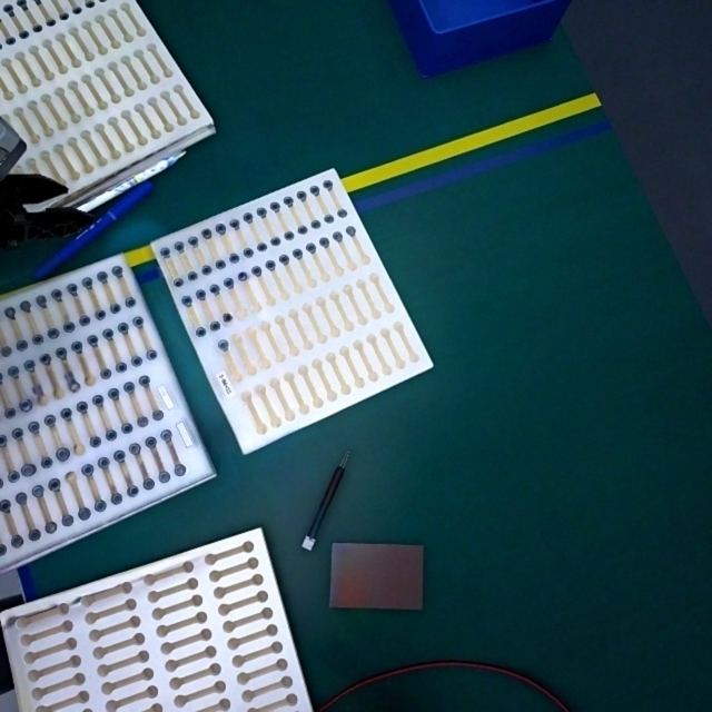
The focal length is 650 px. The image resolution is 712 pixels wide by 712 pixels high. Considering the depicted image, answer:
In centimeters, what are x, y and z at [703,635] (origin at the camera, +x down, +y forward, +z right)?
(27.7, 64.0, 34.5)

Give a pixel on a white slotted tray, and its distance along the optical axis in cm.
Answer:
[60, 384], 62.4 cm

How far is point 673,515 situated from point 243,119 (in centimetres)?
62.2

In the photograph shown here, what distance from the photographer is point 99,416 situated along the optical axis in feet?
2.038

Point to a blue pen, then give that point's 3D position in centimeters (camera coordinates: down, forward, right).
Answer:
(101, 221), at (-13.9, 66.8, -26.3)

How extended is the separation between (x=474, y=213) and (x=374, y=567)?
39.1cm

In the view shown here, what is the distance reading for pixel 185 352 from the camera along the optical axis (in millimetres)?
658

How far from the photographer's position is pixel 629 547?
652mm

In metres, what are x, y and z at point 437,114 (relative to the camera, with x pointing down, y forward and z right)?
(-0.276, 0.736, 0.093)

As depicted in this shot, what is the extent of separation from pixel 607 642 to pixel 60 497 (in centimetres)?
54.6

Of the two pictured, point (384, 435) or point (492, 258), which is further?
point (492, 258)

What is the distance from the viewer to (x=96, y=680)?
1.900 ft

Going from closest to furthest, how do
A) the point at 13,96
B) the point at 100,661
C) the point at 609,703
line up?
1. the point at 100,661
2. the point at 609,703
3. the point at 13,96

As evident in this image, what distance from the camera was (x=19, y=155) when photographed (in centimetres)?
53.6

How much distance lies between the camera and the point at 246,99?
0.721m

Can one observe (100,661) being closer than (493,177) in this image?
Yes

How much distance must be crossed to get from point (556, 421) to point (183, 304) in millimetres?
405

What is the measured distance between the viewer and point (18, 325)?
63.2 centimetres

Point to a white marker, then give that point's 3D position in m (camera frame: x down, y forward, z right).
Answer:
(127, 180), at (-0.184, 0.678, -0.240)

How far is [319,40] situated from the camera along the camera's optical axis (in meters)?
0.743
